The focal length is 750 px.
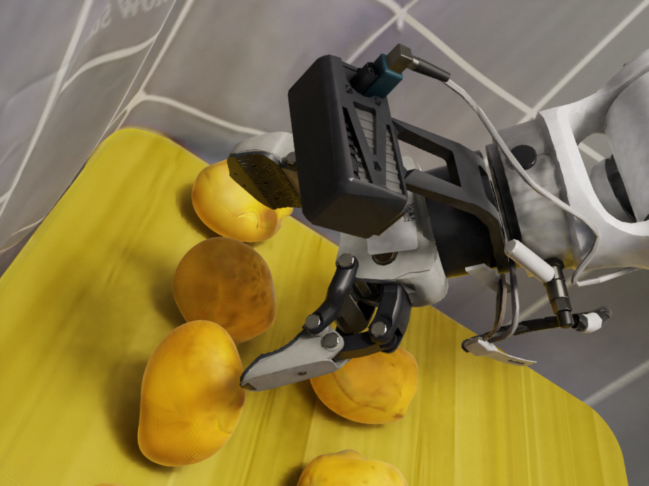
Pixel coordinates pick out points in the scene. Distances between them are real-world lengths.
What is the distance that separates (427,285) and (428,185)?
72 millimetres

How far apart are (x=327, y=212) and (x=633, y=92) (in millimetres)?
175

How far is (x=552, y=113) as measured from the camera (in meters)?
0.353

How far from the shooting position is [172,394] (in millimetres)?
417

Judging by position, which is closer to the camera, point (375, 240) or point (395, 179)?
point (395, 179)

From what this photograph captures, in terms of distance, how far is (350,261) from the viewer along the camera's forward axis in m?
0.361

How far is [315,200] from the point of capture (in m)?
0.275

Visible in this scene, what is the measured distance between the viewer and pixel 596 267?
14.04 inches

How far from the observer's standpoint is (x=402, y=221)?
370 millimetres

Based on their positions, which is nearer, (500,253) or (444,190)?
(444,190)

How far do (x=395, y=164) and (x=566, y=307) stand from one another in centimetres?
11.5

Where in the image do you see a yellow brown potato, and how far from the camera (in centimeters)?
(215, 274), 50.3 centimeters

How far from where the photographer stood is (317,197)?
274 millimetres

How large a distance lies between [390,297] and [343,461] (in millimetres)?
172

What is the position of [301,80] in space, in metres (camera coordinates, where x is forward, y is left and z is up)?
(0.303, 0.009, 0.066)

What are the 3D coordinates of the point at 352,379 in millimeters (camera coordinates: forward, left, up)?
(546, -21, -99)

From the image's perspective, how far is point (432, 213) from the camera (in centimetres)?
35.8

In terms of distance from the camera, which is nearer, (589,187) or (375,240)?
(589,187)
